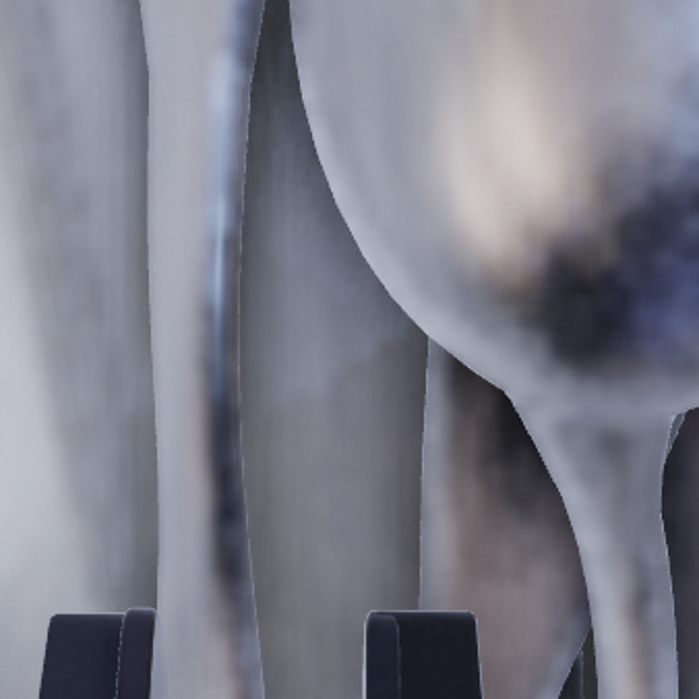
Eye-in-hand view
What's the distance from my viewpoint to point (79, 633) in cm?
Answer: approximately 9.7 cm
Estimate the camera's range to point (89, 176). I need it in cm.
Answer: approximately 11.4 cm
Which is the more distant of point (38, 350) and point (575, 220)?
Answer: point (38, 350)
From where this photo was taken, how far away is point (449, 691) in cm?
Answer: approximately 9.4 cm
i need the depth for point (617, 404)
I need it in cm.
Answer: approximately 9.3 cm
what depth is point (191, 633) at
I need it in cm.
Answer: approximately 11.9 cm
